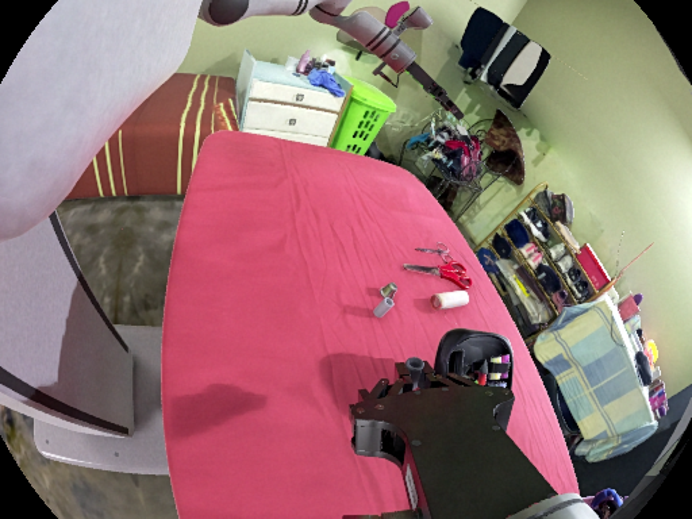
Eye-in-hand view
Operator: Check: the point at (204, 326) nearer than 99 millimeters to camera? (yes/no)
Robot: No.
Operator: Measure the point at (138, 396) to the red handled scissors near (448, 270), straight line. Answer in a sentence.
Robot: Measured in 3D, the distance from the point at (138, 396) to the red handled scissors near (448, 270) is 729 millimeters.
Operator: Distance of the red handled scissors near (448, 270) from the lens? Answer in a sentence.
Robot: The camera sees the red handled scissors near (448, 270) at a depth of 399 millimeters.
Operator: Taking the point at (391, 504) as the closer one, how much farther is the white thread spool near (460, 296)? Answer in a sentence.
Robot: Taking the point at (391, 504) as the reference, the white thread spool near (460, 296) is farther away by 187 millimeters.
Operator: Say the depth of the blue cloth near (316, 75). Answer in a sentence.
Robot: From where the picture was taken, the blue cloth near (316, 75) is about 1338 millimeters away.
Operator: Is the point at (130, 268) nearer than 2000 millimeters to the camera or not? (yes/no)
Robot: Yes.
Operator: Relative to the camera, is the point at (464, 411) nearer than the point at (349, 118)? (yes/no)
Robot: Yes.
